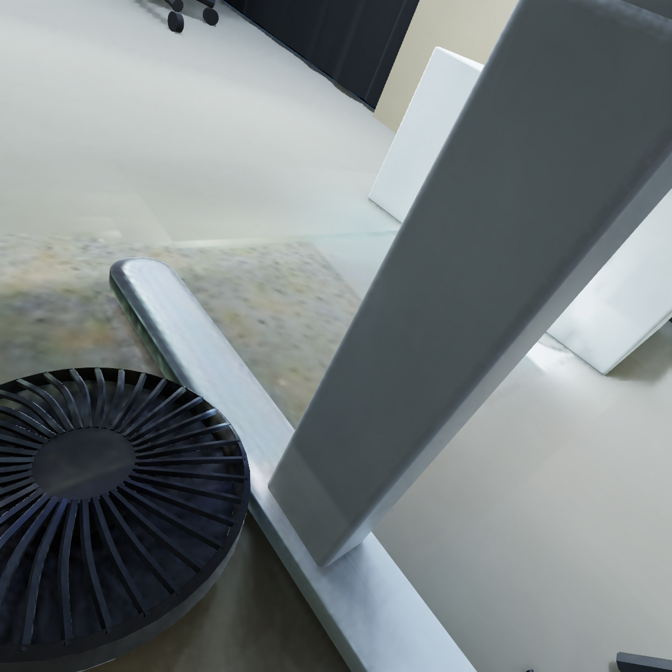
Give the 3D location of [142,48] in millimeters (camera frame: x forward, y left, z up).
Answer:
(1245, 526, 781)

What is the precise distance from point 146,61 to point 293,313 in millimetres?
976

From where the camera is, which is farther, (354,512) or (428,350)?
(354,512)

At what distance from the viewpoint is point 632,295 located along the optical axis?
2.493ft

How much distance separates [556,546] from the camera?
48.9cm

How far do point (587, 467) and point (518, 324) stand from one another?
523 millimetres

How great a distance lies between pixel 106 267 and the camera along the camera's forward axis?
55.1 cm

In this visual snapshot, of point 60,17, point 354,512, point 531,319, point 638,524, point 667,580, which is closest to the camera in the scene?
point 531,319

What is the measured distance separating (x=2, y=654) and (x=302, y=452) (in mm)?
184

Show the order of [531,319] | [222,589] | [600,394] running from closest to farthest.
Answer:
[531,319]
[222,589]
[600,394]

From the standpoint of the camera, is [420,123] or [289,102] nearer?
[420,123]

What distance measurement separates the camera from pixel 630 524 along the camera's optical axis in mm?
560

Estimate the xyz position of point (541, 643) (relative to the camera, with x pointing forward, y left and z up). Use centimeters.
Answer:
(40.2, -18.1, -27.0)

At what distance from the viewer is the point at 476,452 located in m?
0.55

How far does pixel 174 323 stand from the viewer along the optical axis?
18.59 inches

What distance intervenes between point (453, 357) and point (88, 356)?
376 mm

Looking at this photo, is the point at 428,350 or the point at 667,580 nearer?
the point at 428,350

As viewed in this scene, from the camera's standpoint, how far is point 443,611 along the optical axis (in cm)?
39.0

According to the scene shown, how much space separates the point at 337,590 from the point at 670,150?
0.33m

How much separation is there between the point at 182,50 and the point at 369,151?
65.3 centimetres

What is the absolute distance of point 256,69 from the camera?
155.3cm

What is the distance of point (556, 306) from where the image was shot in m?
0.20

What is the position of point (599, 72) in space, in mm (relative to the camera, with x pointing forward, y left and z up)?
(155, -89, 89)
